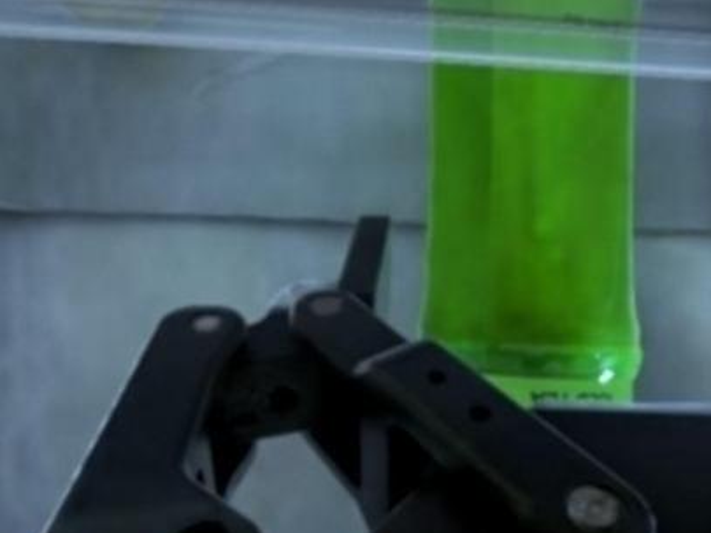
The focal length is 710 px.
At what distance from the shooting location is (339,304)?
119 millimetres

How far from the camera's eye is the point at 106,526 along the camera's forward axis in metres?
0.079

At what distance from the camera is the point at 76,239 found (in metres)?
0.307

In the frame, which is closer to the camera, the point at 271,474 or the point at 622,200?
the point at 622,200

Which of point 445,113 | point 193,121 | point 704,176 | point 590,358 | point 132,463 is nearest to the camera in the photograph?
point 132,463

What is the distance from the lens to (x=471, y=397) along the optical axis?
0.292 feet

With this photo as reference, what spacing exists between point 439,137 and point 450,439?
0.135 meters

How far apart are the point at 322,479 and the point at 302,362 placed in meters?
0.188

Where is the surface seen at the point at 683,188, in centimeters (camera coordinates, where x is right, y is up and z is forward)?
(13.4, 3.2, 27.8)

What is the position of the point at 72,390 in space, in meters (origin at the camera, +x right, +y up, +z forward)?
(-0.114, -0.050, 0.303)

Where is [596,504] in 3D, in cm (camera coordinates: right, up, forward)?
(2.5, -2.5, 7.3)

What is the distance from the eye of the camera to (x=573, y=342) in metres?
0.178

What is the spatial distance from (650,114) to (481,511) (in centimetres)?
24.5

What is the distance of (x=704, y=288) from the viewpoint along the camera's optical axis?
0.919 feet

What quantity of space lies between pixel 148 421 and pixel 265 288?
8.04 inches

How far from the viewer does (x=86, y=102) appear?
30.7 cm

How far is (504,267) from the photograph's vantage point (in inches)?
7.16

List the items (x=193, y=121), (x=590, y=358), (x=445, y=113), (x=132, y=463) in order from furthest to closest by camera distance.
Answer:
(x=193, y=121) → (x=445, y=113) → (x=590, y=358) → (x=132, y=463)

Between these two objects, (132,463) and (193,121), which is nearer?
(132,463)

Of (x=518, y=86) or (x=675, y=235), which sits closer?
(x=518, y=86)

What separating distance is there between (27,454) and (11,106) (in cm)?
13.9

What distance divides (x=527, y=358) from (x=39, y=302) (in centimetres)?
21.6

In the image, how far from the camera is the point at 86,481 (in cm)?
8.5
